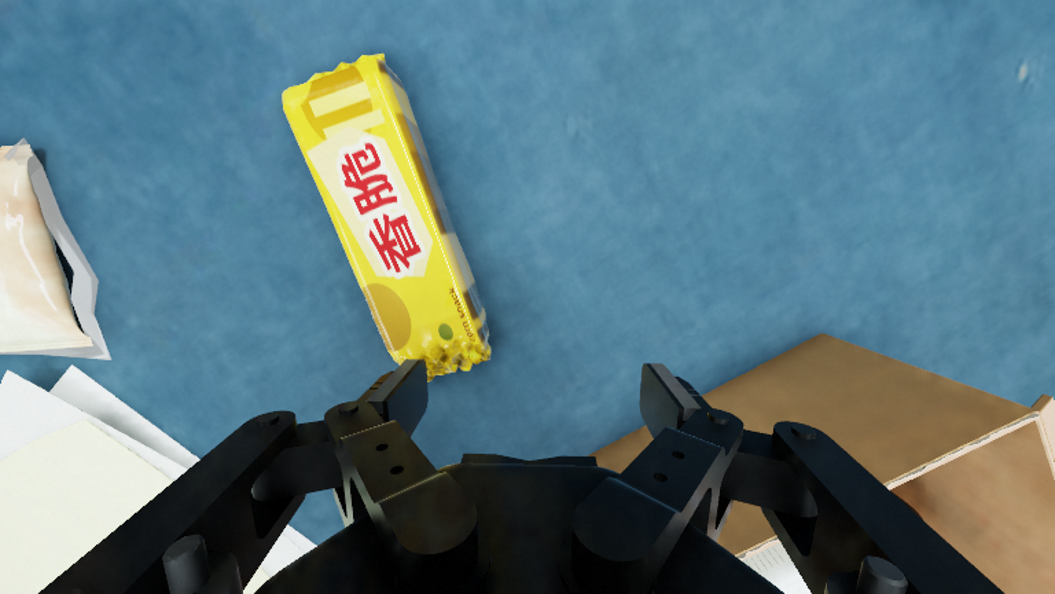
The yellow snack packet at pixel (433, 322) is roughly 63 mm across.
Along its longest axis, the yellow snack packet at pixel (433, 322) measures 178 mm.
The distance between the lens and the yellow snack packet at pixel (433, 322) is 215 mm.
